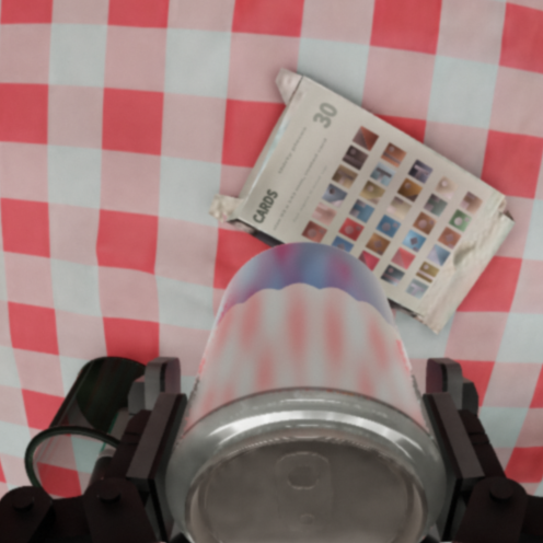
Query: Distance from camera: which is greater, pixel (38,101) or pixel (223,304)?
Result: The more distant is pixel (38,101).
Query: Is the separation between the white card box at (402,201) and the camera under 30 inches? Reply YES or NO.
Result: YES
Query: Which one is more distant from the lens: pixel (203,250) or pixel (253,536)?
Result: Pixel (203,250) is deeper.
Query: What's the as-the-crow-flies distance from pixel (50,68) to pixel (38,101)? Report lengths in inches.
Result: 0.9 inches
